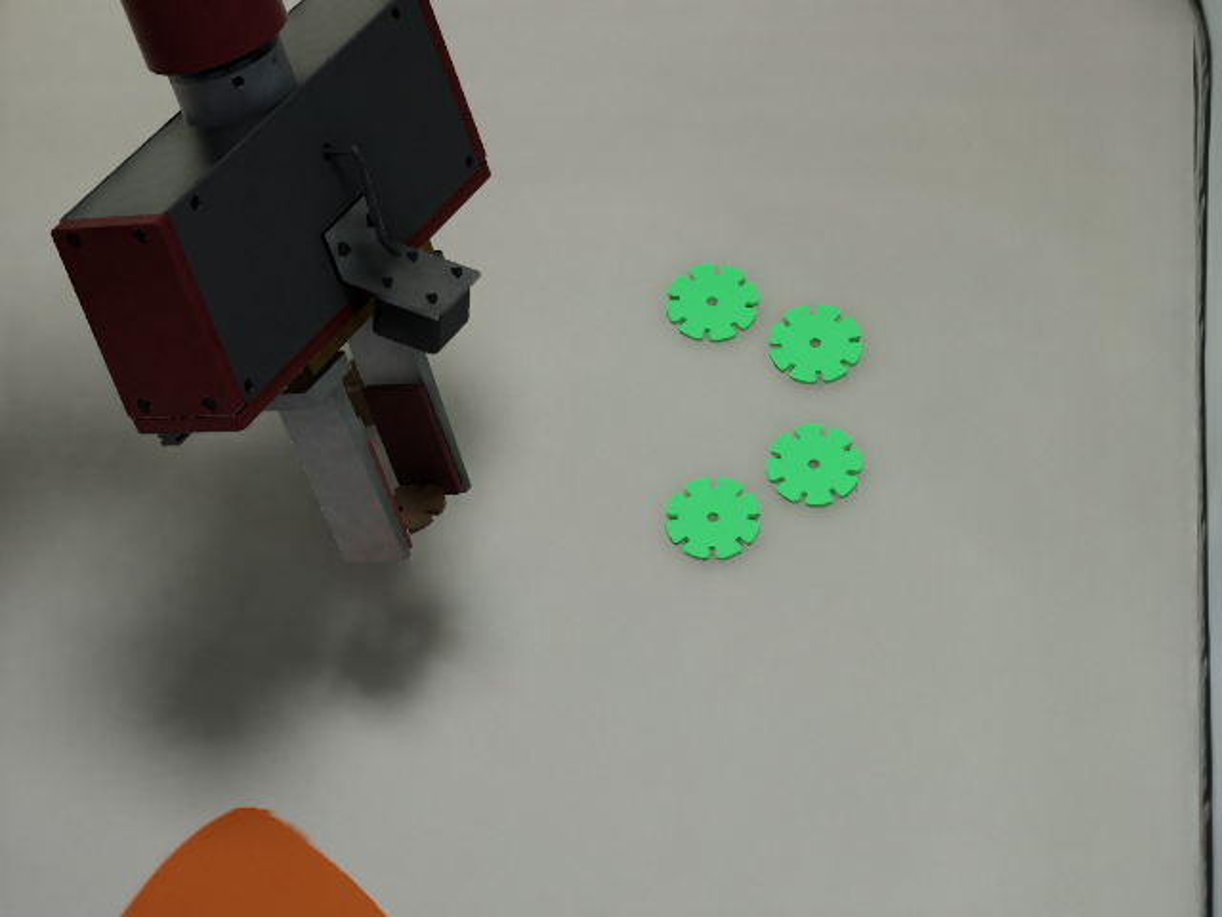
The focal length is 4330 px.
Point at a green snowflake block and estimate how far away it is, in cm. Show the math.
Location: (831, 356)
Opposite edges: (769, 344), (861, 344)
Size in the image = 861 - 769 = 92 px
Actual size ≈ 3.2 cm
Distance from the camera = focal length × actual size / size in the image = 4330 × 3.2 / 92 = 150.6 cm
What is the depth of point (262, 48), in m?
1.356
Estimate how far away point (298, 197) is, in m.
1.339
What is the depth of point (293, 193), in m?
1.337
